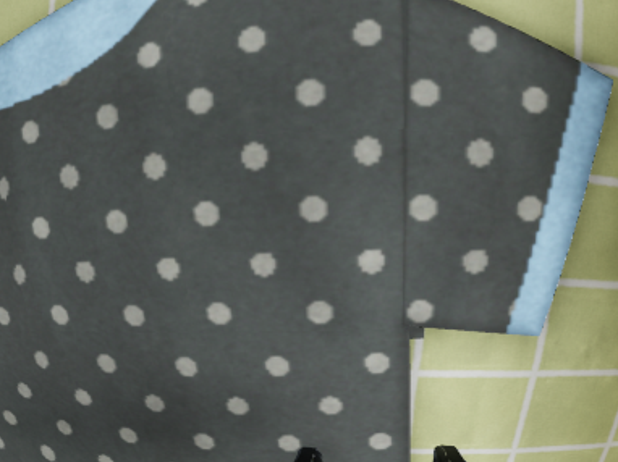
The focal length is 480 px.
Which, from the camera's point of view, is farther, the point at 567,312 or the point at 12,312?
the point at 12,312

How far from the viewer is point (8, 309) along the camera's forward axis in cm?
17.8

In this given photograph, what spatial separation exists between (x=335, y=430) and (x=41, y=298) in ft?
0.426

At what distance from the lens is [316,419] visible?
172mm

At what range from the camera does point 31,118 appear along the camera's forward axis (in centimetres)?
15.7

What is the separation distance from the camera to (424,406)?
6.77 inches

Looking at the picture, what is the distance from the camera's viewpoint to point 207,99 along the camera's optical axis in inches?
5.86

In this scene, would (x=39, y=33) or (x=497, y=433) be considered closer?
(x=39, y=33)

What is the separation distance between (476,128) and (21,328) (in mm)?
196

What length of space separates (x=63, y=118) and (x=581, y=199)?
18.3 centimetres

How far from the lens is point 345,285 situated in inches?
6.23

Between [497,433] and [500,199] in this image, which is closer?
[500,199]

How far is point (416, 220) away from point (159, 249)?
8.8cm

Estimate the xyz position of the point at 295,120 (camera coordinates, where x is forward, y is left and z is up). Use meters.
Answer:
(0.147, 0.005, 0.035)

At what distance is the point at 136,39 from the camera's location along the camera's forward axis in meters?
0.146

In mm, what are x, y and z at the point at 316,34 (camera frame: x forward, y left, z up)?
(140, -1, 61)

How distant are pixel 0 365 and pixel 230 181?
0.146 m

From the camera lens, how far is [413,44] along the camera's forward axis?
137 millimetres

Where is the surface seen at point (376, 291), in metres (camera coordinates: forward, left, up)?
(0.158, -0.022, -0.020)

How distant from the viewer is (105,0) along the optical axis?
5.66 inches
